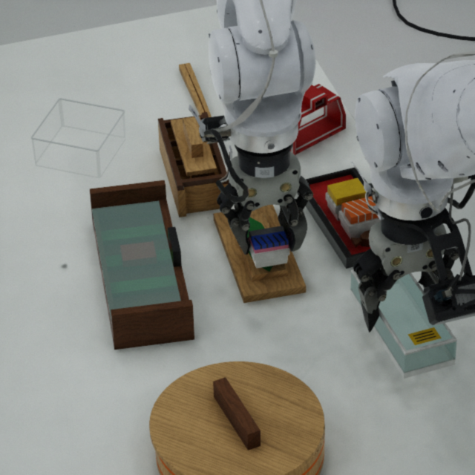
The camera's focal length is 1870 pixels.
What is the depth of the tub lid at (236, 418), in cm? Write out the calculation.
Real span ≈ 17.6 cm
Edges: (149, 418), (324, 418)
Span in pixels = 324 - 149 = 175 px
Distance from the camera = focal length × real span / span in pixels = 1870 × 17.6 / 175 = 188.1 cm
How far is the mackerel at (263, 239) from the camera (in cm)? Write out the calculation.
Real span ≈ 4.0 cm
Edges: (250, 242), (286, 236)
Span in pixels = √((286 - 250)² + (242 - 236)²) = 36 px
Distance from the camera = focal length × real span / span in pixels = 1870 × 4.0 / 36 = 207.8 cm
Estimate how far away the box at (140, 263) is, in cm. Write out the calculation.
Real span ≈ 9.1 cm
Edges: (100, 271), (181, 257)
Span in pixels = √((181 - 100)² + (271 - 257)²) = 82 px
Distance from the camera = focal length × real span / span in pixels = 1870 × 9.1 / 82 = 207.5 cm
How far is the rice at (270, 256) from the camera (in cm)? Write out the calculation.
Real span ≈ 4.4 cm
Edges: (250, 252), (287, 260)
Span in pixels = √((287 - 250)² + (260 - 252)²) = 38 px
Distance from the camera = focal length × real span / span in pixels = 1870 × 4.4 / 38 = 216.5 cm
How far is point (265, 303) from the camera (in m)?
2.083
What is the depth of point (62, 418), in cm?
194.8
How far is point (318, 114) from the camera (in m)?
2.361
